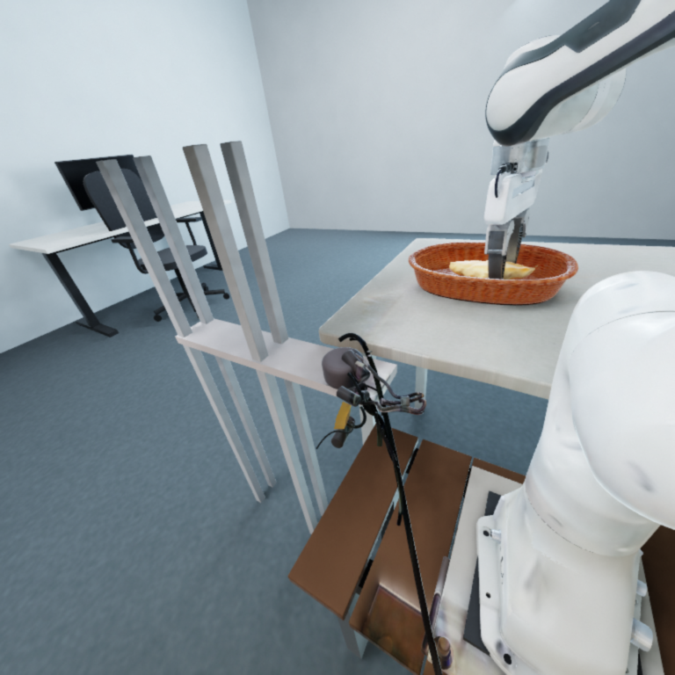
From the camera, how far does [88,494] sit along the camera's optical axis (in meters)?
1.24

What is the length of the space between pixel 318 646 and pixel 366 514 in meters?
0.58

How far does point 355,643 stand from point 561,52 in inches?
43.96

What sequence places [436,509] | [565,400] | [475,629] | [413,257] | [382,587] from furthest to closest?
[413,257] > [436,509] > [382,587] > [475,629] > [565,400]

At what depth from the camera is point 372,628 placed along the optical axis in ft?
1.30

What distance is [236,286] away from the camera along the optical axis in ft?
1.69

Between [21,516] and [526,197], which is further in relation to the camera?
[21,516]

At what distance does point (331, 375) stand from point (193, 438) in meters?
1.23

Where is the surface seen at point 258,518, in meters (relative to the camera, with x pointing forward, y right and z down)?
(1.085, -0.285, 0.653)

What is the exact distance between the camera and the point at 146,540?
1061 mm

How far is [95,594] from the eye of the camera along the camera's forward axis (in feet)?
3.09

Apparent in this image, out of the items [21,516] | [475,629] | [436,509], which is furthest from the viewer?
[21,516]

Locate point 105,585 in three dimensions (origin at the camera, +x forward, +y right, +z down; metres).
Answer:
(0.960, -0.744, 0.795)

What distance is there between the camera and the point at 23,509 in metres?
1.22

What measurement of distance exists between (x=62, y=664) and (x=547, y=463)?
1.33 meters

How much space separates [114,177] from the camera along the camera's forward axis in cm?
54.1

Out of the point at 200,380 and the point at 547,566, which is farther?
the point at 200,380

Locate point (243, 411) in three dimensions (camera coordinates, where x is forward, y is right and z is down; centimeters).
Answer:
(94.6, -29.8, 23.4)

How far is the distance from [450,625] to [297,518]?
0.80m

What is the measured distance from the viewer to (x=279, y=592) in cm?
89.5

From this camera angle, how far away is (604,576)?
0.31 meters

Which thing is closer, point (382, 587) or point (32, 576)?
point (382, 587)

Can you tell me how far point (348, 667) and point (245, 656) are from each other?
0.892 feet
